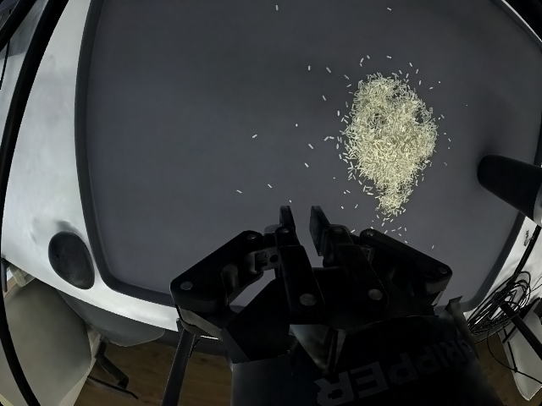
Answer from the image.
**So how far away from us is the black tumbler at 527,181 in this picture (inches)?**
Its depth is about 6.3 in.

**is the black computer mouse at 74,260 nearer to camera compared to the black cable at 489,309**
Yes

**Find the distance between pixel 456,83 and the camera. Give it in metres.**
Pixel 456,83 sits about 0.216 m away.

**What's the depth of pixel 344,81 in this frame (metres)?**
Pixel 344,81 sits about 0.227 m away.

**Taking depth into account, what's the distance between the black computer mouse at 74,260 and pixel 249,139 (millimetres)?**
Best guess: 353 mm.

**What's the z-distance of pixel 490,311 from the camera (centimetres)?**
Pixel 490,311 sits about 37.1 cm away.

